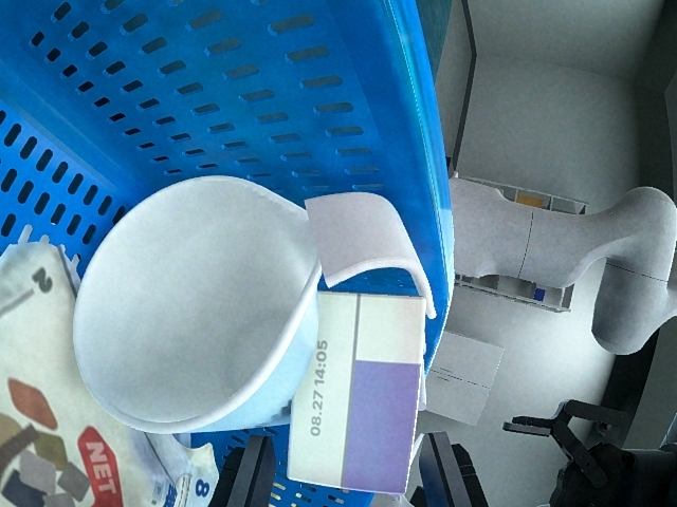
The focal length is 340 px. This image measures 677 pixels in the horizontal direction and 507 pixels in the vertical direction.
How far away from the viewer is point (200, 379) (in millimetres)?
141

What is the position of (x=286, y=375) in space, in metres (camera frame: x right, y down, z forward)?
(-0.013, 0.031, 0.080)

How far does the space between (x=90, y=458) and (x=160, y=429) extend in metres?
0.043

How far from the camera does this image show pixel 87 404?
3.13 inches

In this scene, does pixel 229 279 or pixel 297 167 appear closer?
pixel 297 167

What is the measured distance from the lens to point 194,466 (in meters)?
0.143

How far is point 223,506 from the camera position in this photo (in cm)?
7.7

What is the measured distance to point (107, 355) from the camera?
0.089 m

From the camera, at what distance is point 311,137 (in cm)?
8.1

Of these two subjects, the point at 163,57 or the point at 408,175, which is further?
the point at 408,175

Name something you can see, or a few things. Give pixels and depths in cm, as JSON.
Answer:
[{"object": "blue basket", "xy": [380, 81], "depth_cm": 6.0}, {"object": "white purple box", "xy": [369, 421], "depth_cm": 9.1}, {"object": "cup", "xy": [167, 295], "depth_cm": 12.9}]

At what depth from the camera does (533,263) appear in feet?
1.343

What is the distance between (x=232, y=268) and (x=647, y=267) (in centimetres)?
49.7

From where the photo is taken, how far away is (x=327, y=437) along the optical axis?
0.301ft

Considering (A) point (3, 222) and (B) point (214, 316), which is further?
(B) point (214, 316)

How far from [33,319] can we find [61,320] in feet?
0.035

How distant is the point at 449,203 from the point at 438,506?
0.342ft

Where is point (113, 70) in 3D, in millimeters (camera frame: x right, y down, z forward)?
(-82, -67, 91)
